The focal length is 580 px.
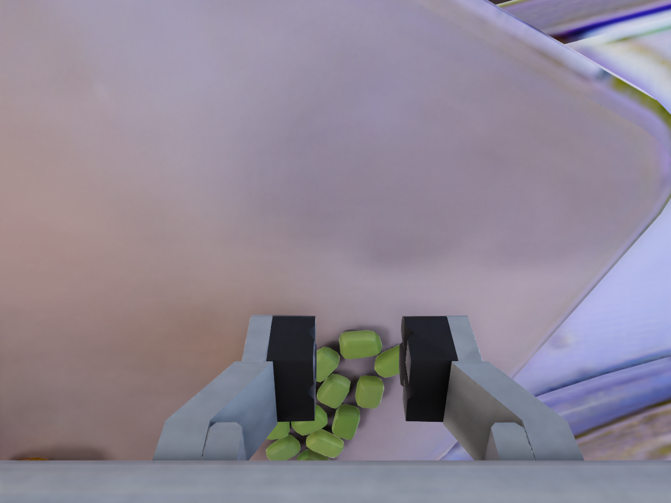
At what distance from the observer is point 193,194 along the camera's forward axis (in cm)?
14.7

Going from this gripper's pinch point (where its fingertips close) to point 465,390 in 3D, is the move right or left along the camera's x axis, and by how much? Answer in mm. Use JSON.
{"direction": "right", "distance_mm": 20}

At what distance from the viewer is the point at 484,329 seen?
169mm

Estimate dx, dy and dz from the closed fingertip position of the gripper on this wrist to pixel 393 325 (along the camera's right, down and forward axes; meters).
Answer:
(0.012, 0.002, 0.031)

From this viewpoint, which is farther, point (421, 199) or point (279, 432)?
point (279, 432)

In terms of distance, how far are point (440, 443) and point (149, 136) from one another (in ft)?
0.44

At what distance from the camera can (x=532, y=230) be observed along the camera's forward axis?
0.15 metres

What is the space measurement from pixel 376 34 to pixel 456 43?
1.8 cm

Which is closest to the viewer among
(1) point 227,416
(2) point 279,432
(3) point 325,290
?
(1) point 227,416

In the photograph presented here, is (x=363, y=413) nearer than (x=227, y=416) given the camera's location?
No

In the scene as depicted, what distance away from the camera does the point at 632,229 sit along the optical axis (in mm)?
153

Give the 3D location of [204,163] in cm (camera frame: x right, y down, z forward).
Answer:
(-3.2, -2.2, 14.2)

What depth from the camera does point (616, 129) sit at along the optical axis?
0.14 m

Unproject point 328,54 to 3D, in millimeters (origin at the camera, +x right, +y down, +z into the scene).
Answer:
(-2, -44, 129)

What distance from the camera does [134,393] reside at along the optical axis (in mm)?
183

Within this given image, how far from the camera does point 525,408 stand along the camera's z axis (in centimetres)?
10.4

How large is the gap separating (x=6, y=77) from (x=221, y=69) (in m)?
0.05

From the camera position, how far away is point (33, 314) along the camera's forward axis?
16.7 cm

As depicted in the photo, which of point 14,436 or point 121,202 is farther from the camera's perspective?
point 14,436

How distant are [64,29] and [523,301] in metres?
0.13

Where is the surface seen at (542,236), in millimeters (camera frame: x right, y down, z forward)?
(55, -4, 153)

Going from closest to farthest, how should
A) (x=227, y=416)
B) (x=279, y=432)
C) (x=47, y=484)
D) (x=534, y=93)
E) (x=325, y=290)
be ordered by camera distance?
1. (x=47, y=484)
2. (x=227, y=416)
3. (x=534, y=93)
4. (x=325, y=290)
5. (x=279, y=432)

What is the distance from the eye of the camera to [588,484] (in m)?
0.08

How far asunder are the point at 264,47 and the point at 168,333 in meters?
0.09

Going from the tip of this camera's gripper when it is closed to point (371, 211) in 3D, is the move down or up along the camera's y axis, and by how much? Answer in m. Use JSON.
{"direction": "up", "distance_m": 0.030}

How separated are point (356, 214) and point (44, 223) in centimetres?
8.1

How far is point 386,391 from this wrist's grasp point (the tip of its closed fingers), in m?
0.05
